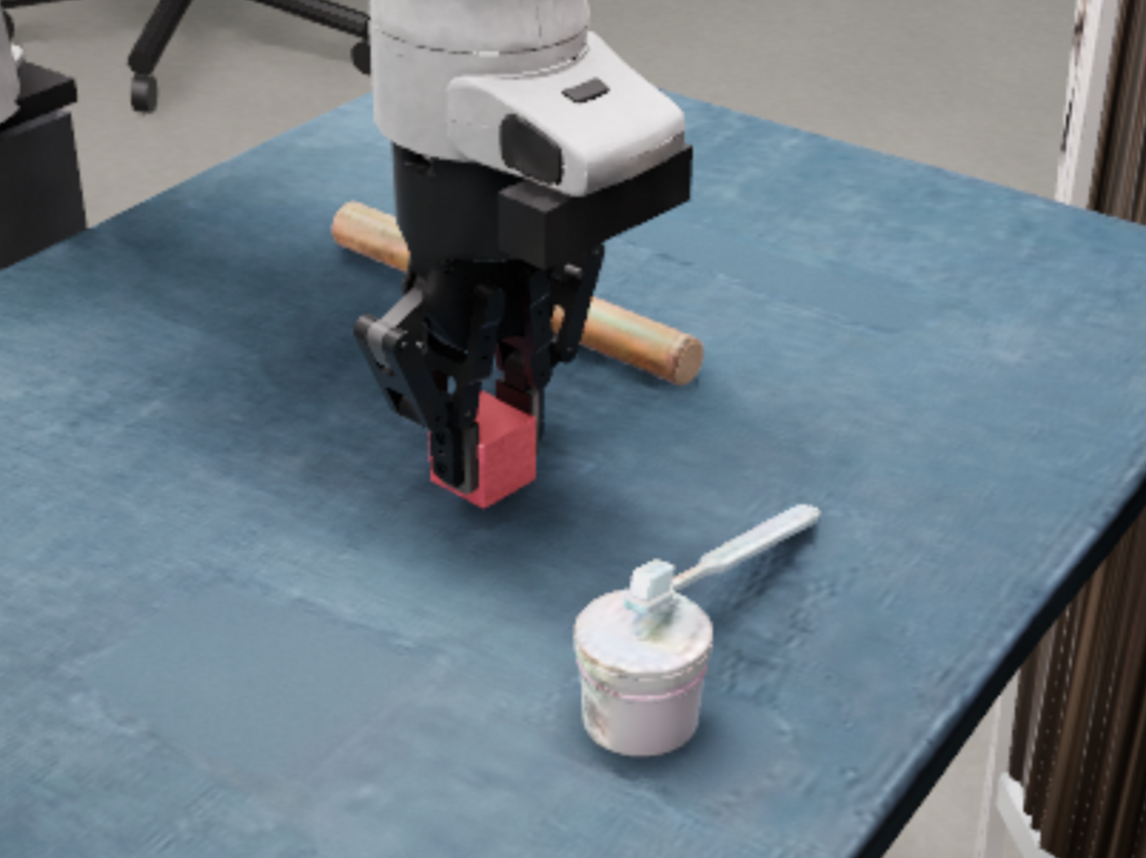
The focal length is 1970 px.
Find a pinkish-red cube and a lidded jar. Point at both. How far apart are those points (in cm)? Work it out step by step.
Pinkish-red cube: pixel (517, 466), depth ≈ 91.6 cm
Lidded jar: pixel (637, 719), depth ≈ 76.2 cm
Offset in the image plane ≈ 12.4 cm
Depth offset = 91.6 - 76.2 = 15.4 cm
Distance = √(offset in the image plane² + depth offset²) = √(12.4² + 15.4²) = 19.8 cm
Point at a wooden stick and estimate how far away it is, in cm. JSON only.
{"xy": [625, 343], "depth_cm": 101.0}
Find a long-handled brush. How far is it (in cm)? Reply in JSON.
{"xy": [662, 588], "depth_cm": 76.5}
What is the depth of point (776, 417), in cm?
99.5
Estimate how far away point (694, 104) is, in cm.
131.9
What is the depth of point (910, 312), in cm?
110.0
